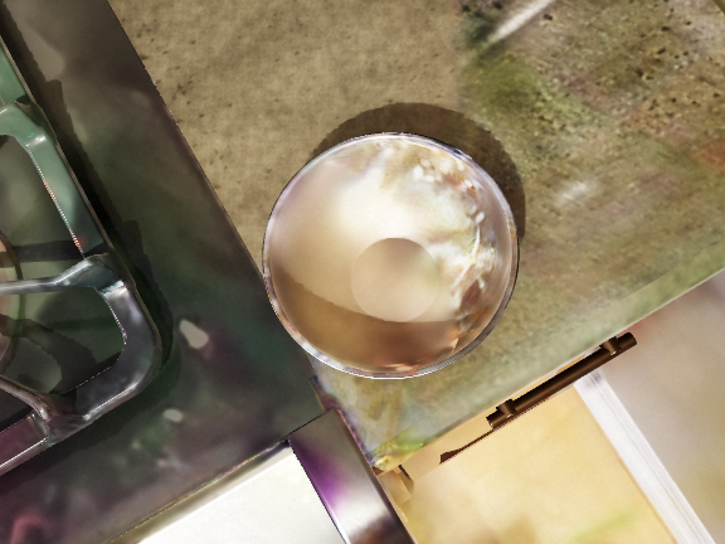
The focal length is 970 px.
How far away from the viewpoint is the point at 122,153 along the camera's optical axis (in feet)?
1.84

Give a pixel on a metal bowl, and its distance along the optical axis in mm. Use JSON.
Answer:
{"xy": [412, 237], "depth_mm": 533}

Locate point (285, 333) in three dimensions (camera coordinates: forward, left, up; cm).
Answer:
(52.8, 4.2, -3.3)

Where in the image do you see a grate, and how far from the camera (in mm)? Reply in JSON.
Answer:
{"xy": [53, 422], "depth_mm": 480}

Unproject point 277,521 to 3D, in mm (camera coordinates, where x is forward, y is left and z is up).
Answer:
(509, 45, -131)

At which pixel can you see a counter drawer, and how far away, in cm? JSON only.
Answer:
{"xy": [626, 343], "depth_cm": 64.1}

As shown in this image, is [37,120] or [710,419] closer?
[37,120]

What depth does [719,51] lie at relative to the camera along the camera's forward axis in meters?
0.55

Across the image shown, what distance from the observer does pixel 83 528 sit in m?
0.51

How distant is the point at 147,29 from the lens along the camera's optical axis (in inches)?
22.91

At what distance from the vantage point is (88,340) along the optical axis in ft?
1.76

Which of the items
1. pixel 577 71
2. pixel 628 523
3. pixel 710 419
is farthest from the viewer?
pixel 628 523

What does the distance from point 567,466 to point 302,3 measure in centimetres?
97.3

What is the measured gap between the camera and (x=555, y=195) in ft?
1.75

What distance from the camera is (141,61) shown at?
0.57 metres

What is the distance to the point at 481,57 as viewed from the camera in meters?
0.56

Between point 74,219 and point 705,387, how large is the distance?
68.6 cm

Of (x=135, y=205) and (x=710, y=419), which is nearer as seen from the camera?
(x=135, y=205)

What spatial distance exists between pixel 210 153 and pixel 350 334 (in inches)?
5.41

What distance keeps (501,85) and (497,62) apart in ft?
0.05
